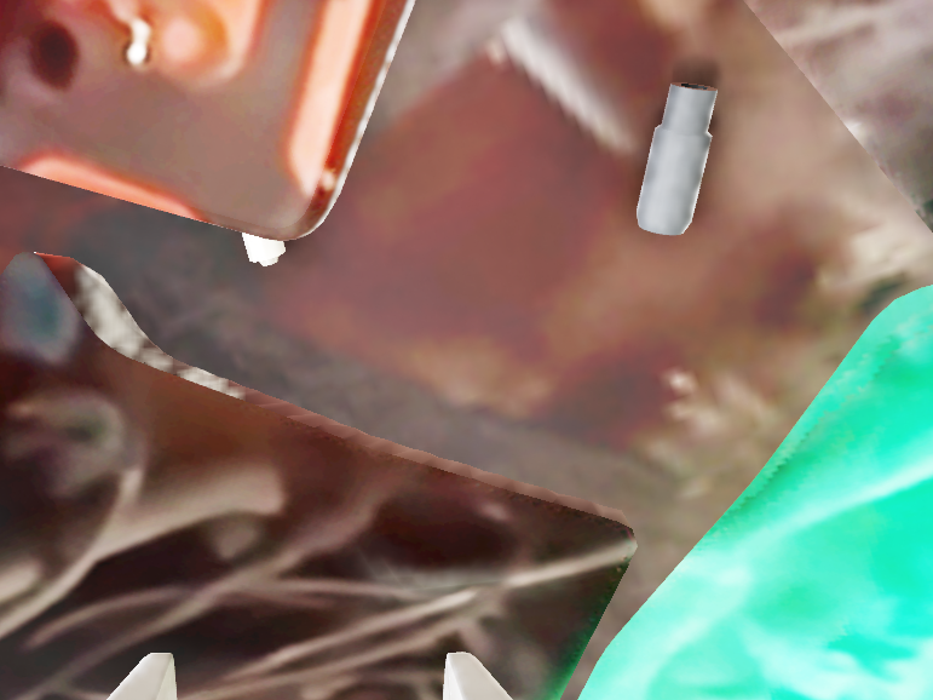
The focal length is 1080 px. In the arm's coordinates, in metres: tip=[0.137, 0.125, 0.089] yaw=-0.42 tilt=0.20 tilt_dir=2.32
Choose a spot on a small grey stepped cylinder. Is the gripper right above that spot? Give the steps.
Small grey stepped cylinder: at (657, 212)
Where the gripper would land: (423, 292)
Error right in the image ~ 0.052 m
Error up in the image ~ 0.025 m
Image right, in the arm's axes = (cos(yaw), sin(yaw)) = (cos(-0.42), sin(-0.42)) = (0.913, -0.408)
Image up, in the arm's axes = (-sin(yaw), cos(yaw)) = (0.408, 0.913)
Move = error right * image right + error up * image up = 0.052 * (0.913, -0.408) + 0.025 * (0.408, 0.913) = (0.058, 0.002) m
Goal = tip + move = (0.137, 0.125) + (0.058, 0.002) = (0.195, 0.127) m
Length of the move = sqrt(0.058**2 + 0.002**2) = 0.058 m
Lined up (within 0.02 m)? 0.058 >= 0.02, so no
